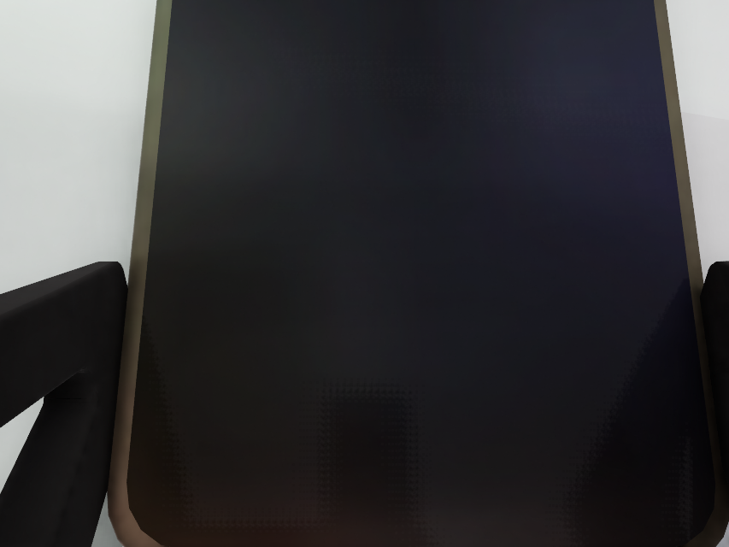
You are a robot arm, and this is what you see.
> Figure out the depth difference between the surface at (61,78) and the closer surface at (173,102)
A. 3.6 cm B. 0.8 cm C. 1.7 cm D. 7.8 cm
A. 3.6 cm
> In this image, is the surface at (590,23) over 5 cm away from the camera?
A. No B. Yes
B. Yes
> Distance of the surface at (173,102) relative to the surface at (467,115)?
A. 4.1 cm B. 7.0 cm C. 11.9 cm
A. 4.1 cm
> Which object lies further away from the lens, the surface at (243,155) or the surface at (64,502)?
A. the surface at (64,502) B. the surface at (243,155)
B. the surface at (243,155)
